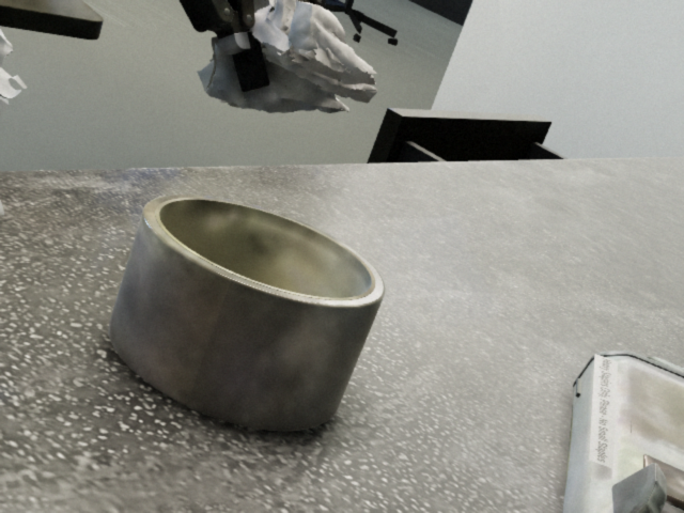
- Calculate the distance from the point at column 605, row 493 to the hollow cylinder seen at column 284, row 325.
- 4.8 inches
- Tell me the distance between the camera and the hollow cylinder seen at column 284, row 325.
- 13.7 inches
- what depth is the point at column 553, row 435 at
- 17.3 inches
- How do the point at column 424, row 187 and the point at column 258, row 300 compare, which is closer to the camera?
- The point at column 258, row 300
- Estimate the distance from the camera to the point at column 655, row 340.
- 23.0 inches
